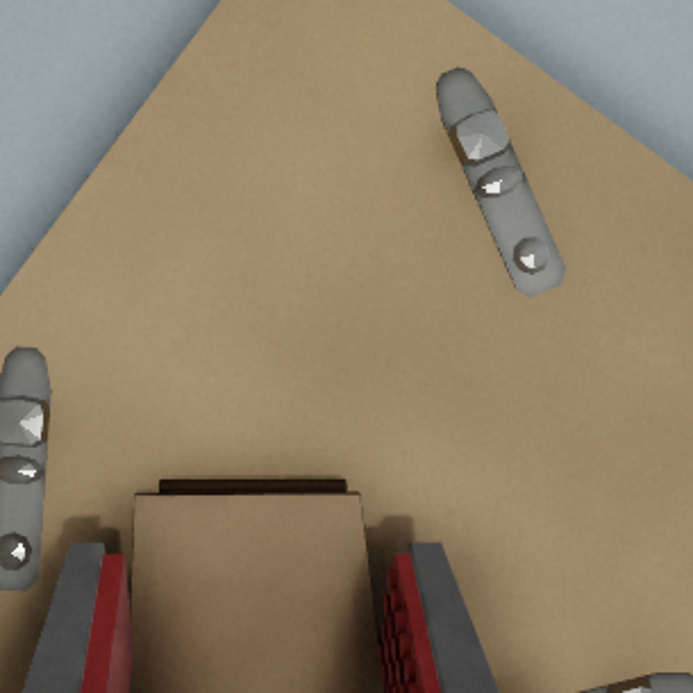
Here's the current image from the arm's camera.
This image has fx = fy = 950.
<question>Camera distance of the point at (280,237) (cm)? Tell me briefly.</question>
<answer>Close to 14.7 cm.</answer>
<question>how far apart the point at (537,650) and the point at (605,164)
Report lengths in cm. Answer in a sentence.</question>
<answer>They're about 7.6 cm apart.</answer>
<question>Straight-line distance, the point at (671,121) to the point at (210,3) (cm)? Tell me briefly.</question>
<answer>8.2 cm or so.</answer>
